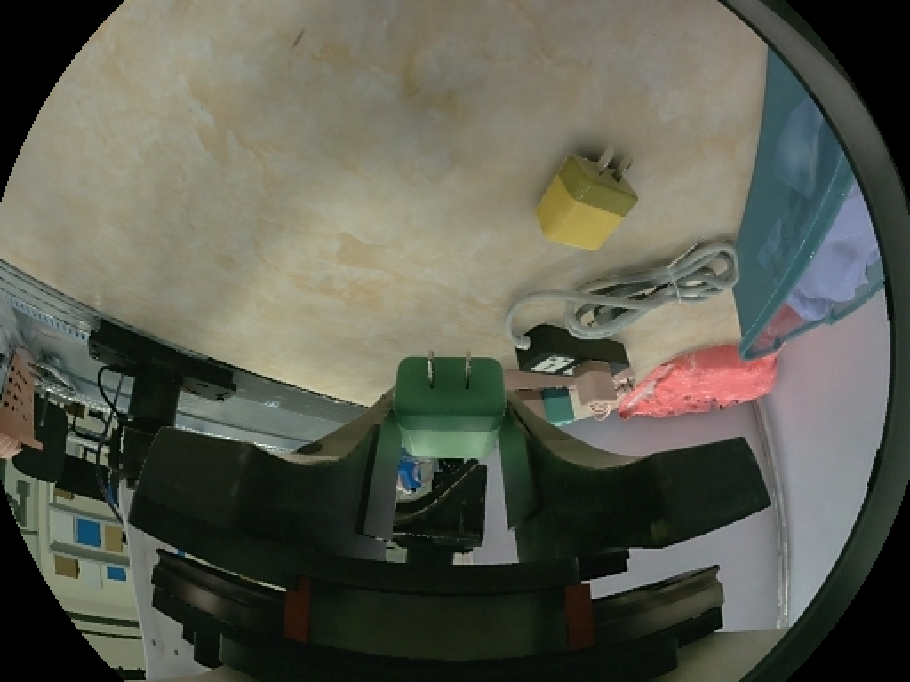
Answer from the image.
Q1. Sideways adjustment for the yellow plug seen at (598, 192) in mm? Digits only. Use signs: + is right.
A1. 73

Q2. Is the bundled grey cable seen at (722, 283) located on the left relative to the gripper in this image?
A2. no

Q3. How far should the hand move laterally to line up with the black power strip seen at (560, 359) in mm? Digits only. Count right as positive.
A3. 109

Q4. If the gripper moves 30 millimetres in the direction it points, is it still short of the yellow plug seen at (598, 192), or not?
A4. yes

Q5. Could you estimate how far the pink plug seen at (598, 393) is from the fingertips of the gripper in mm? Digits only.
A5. 221

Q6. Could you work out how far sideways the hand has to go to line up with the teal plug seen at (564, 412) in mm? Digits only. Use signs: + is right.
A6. 141

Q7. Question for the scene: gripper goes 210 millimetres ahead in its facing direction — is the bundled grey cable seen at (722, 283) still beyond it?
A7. no

